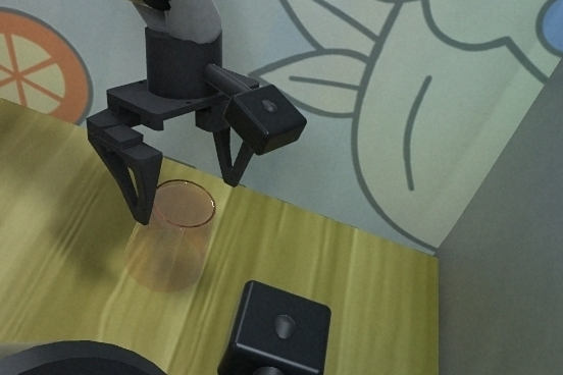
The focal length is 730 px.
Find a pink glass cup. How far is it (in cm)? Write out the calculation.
Position in the image: (155, 247)
Endpoints: (151, 290), (196, 183)
Size in the image = √((196 - 151)² + (290 - 183)²) = 116 px
Physical size ≈ 9.8 cm
Distance = focal length × physical size / size in the image = 730 × 9.8 / 116 = 61.7 cm
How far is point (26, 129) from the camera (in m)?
0.715
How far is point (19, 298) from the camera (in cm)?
57.9
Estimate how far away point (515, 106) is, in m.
0.686
